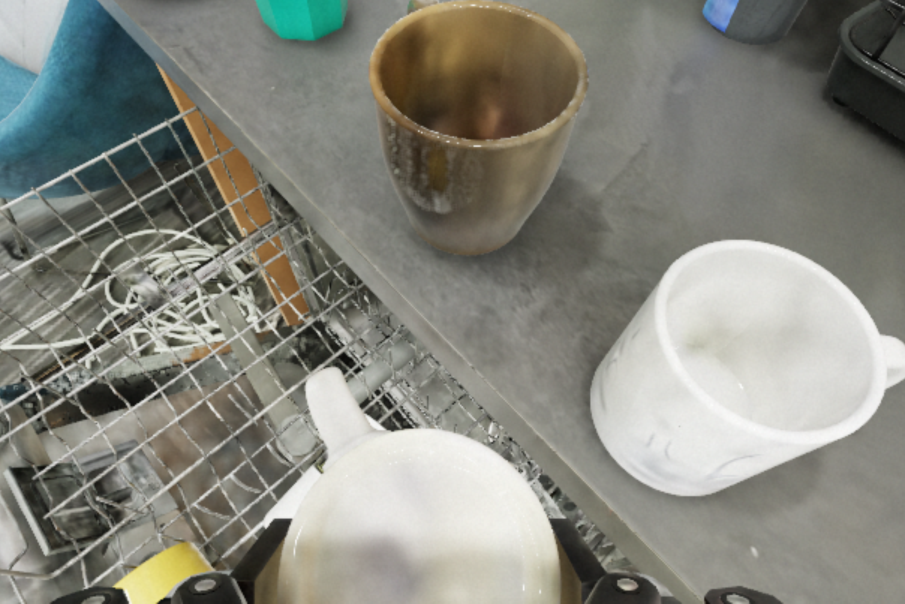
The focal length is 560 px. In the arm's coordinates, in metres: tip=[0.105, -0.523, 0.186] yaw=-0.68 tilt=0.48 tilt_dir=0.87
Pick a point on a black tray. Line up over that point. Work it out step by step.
Black tray: pixel (886, 89)
Spot straight below the gripper: (426, 579)
Offset right in the image ~ 0.288 m
Offset up in the image ~ 0.262 m
Image right, in the arm's axes = (cos(yaw), sin(yaw)) = (cos(-0.68), sin(-0.68)) = (0.778, -0.629)
Image up, in the arm's axes = (-sin(yaw), cos(yaw)) = (0.629, 0.778)
Move = offset right * image right + offset up * image up = 0.288 * (0.778, -0.629) + 0.262 * (0.629, 0.778) = (0.389, 0.023) m
Goal = tip + move = (0.105, -0.523) + (0.389, 0.023) = (0.494, -0.500) m
Distance to move = sqrt(0.389**2 + 0.023**2) = 0.390 m
Lined up before the move (within 0.02 m)? 0.390 >= 0.02, so no
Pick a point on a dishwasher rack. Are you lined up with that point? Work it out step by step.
Dishwasher rack: pixel (297, 432)
Spot straight below the gripper: (426, 579)
Offset right in the image ~ -0.129 m
Offset up in the image ~ 0.134 m
Image right, in the arm's axes = (cos(yaw), sin(yaw)) = (cos(-0.68), sin(-0.68)) = (0.778, -0.629)
Image up, in the arm's axes = (-sin(yaw), cos(yaw)) = (0.629, 0.778)
Move = offset right * image right + offset up * image up = -0.129 * (0.778, -0.629) + 0.134 * (0.629, 0.778) = (-0.016, 0.185) m
Goal = tip + move = (0.105, -0.523) + (-0.016, 0.185) = (0.089, -0.338) m
Distance to move = sqrt((-0.016)**2 + 0.185**2) = 0.186 m
Lined up (within 0.02 m)? 0.186 >= 0.02, so no
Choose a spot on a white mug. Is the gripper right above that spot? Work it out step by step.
White mug: pixel (761, 387)
Spot straight below the gripper: (426, 579)
Offset right in the image ~ 0.158 m
Offset up in the image ~ 0.073 m
Image right, in the arm's axes = (cos(yaw), sin(yaw)) = (cos(-0.68), sin(-0.68)) = (0.778, -0.629)
Image up, in the arm's axes = (-sin(yaw), cos(yaw)) = (0.629, 0.778)
Move = offset right * image right + offset up * image up = 0.158 * (0.778, -0.629) + 0.073 * (0.629, 0.778) = (0.169, -0.043) m
Goal = tip + move = (0.105, -0.523) + (0.169, -0.043) = (0.274, -0.566) m
Distance to move = sqrt(0.169**2 + (-0.043)**2) = 0.174 m
Lined up (within 0.02 m)? 0.174 >= 0.02, so no
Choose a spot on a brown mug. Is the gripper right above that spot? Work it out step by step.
Brown mug: pixel (456, 107)
Spot straight below the gripper: (426, 579)
Offset right in the image ~ 0.017 m
Offset up in the image ~ 0.235 m
Image right, in the arm's axes = (cos(yaw), sin(yaw)) = (cos(-0.68), sin(-0.68)) = (0.778, -0.629)
Image up, in the arm's axes = (-sin(yaw), cos(yaw)) = (0.629, 0.778)
Move = offset right * image right + offset up * image up = 0.017 * (0.778, -0.629) + 0.235 * (0.629, 0.778) = (0.161, 0.172) m
Goal = tip + move = (0.105, -0.523) + (0.161, 0.172) = (0.266, -0.351) m
Distance to move = sqrt(0.161**2 + 0.172**2) = 0.236 m
Lined up (within 0.02 m)? 0.236 >= 0.02, so no
